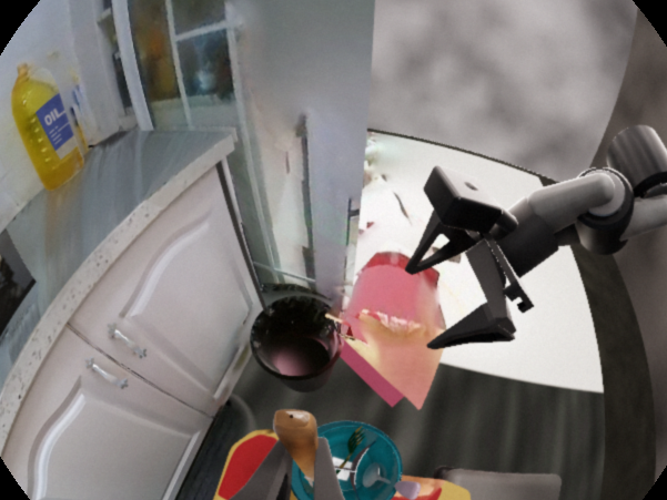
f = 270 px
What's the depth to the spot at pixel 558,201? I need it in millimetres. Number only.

150

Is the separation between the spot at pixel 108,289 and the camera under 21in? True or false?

true

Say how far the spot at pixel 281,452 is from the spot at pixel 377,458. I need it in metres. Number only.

0.323

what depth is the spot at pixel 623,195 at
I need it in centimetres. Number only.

10.8

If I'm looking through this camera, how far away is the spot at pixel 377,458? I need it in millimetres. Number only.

293

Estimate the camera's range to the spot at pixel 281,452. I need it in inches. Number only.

2.8

